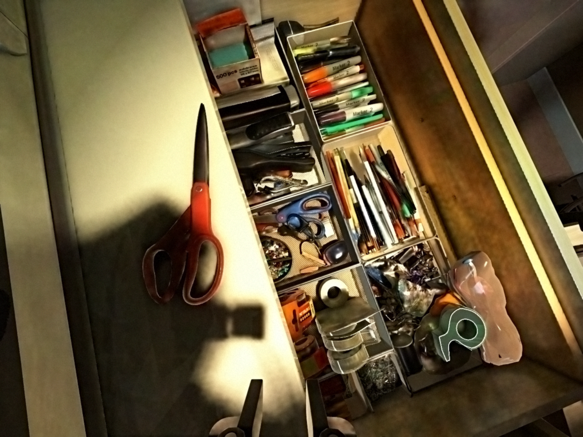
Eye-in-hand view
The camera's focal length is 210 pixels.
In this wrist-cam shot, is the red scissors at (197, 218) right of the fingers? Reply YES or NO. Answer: NO
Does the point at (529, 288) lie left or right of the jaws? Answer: right
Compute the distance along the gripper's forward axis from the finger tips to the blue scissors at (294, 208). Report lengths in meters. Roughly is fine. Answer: 0.25 m
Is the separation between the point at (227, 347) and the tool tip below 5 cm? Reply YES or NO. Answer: NO
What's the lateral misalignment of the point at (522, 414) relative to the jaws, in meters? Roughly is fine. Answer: 0.30 m right
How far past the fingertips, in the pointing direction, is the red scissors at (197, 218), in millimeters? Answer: 66 mm
